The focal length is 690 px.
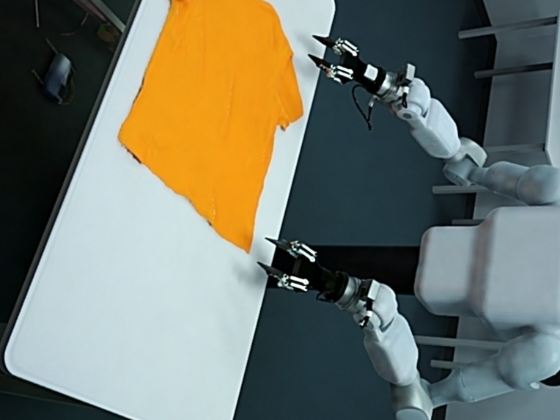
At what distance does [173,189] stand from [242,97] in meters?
0.309

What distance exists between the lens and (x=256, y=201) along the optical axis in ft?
5.056

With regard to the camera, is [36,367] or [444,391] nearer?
[36,367]

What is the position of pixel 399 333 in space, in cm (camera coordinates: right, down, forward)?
(26.7, 27.6, 155.4)

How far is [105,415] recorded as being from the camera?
2169mm

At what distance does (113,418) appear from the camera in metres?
2.196

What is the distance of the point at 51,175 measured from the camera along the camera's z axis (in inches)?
79.15

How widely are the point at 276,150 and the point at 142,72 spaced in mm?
466

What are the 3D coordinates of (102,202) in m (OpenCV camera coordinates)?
(-0.293, -0.012, 1.147)

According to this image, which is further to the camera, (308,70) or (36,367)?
(308,70)

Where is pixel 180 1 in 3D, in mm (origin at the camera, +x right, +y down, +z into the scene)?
(-187, -391, 1315)

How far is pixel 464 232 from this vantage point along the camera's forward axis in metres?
1.711

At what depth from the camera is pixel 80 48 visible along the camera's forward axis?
6.953 feet

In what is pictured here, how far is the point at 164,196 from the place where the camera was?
1.280 metres

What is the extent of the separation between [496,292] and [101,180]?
0.929 metres

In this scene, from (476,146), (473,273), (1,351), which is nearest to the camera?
(1,351)

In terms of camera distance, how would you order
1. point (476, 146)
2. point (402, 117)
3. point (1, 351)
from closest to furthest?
point (1, 351), point (402, 117), point (476, 146)

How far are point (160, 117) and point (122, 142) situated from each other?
11.4 cm

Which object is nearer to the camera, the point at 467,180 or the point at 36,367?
the point at 36,367

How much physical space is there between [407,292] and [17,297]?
3.469ft

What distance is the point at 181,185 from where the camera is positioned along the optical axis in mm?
1315

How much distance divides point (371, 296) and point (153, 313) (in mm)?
449

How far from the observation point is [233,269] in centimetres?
146.3
